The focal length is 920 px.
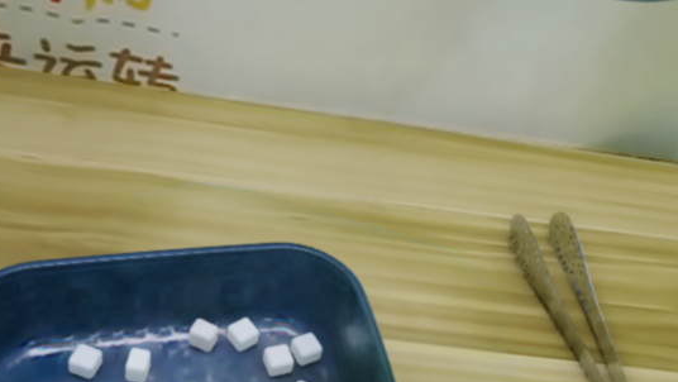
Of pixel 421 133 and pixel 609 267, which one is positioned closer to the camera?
pixel 609 267

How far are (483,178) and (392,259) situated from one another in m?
0.135

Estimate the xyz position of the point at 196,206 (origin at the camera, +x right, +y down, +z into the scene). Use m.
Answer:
(-0.108, 0.012, 0.700)

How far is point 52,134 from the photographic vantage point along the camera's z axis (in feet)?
2.400

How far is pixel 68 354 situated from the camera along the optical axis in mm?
582

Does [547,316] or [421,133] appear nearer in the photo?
[547,316]

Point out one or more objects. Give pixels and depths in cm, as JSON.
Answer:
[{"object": "white sugar cube", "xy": [208, 339], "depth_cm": 59.0}]

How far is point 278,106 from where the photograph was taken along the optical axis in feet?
2.645

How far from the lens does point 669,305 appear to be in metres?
0.708

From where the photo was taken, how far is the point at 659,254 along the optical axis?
748 millimetres

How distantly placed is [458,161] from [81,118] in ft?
1.039

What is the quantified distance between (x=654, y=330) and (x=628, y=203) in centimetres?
14.0

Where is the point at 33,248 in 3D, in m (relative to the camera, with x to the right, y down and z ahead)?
(-0.213, 0.040, 0.644)

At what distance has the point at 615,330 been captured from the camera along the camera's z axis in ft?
2.229

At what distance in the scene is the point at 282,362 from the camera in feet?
1.933

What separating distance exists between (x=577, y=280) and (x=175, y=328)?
30.2cm

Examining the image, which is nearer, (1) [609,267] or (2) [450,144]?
(1) [609,267]

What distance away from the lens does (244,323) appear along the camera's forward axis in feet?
1.991
